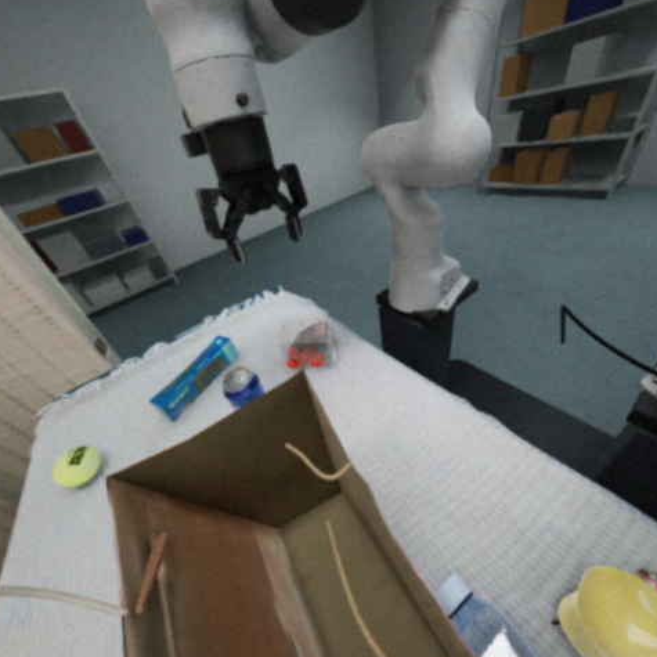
<question>Which would the camera see as farther away: the clear plastic box at (299, 349) or the brown paper bag at (320, 617)?</question>
<answer>The clear plastic box</answer>
<question>how far away is the blue box at (176, 399) from the camera in this shot</question>
<answer>562 mm</answer>
<question>Compared with the point at (313, 630), is the point at (422, 291) farther from the camera?</question>
<answer>Yes</answer>
